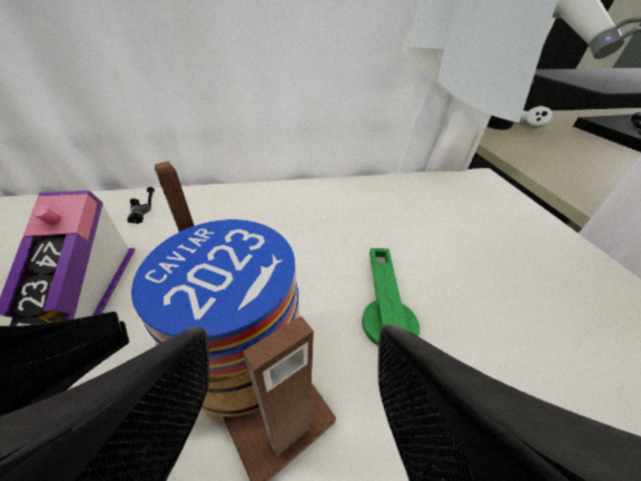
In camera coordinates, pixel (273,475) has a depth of 23.9 cm.
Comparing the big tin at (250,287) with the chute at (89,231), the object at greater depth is the chute.
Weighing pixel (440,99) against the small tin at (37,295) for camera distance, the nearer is the small tin at (37,295).
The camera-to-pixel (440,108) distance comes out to 60.4 cm.
